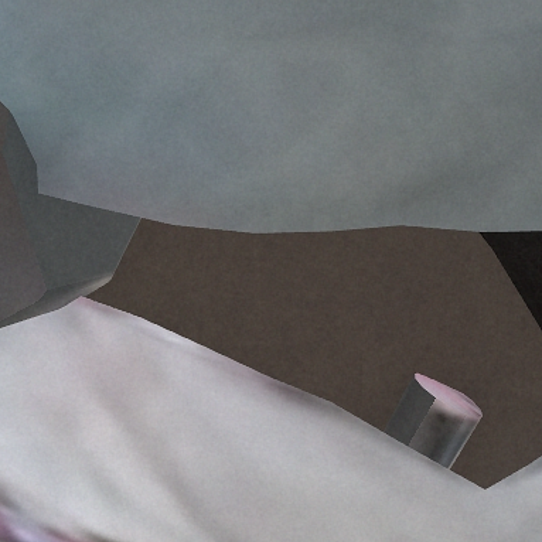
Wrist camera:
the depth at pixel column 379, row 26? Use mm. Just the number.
41
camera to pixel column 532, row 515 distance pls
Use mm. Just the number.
61
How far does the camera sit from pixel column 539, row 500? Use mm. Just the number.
60
